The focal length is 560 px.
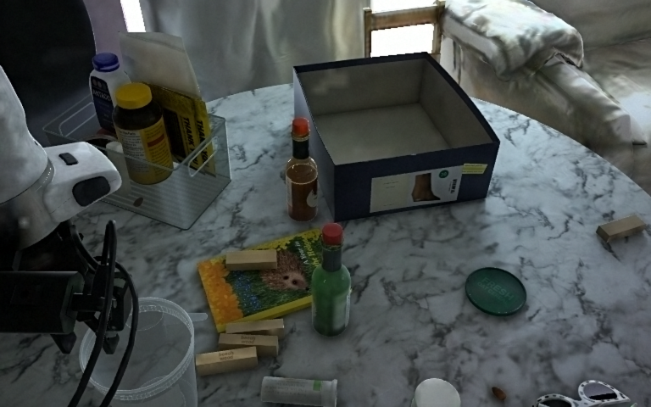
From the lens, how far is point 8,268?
0.424 meters

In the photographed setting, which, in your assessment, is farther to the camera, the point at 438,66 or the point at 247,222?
the point at 438,66

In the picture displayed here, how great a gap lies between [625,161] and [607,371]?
1.135 m

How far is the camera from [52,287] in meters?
0.402

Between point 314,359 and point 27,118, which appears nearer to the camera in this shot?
point 314,359

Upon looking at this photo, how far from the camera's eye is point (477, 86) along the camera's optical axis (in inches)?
82.25

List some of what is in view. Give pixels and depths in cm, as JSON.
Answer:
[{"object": "wooden block", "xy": [634, 225], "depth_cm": 88.5}, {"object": "green lid", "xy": [501, 298], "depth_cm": 78.8}, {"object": "green bottle", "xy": [336, 287], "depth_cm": 67.7}, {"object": "clear case", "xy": [158, 187], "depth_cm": 84.3}, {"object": "dark box", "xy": [429, 142], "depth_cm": 106.6}]

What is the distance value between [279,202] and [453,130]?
35.2 cm

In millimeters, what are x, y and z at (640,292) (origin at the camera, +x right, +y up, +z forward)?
(451, -127, 807)

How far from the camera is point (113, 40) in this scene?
192.0cm

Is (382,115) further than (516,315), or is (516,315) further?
(382,115)

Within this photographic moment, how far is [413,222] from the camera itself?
907mm

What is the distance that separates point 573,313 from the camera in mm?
778

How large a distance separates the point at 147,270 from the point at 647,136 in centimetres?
158.0

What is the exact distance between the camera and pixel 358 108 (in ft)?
3.738

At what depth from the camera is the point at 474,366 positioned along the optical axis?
71.5 centimetres

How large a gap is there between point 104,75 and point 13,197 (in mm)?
539

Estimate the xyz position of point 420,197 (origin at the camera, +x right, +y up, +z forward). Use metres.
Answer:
(0.153, 0.009, 0.912)
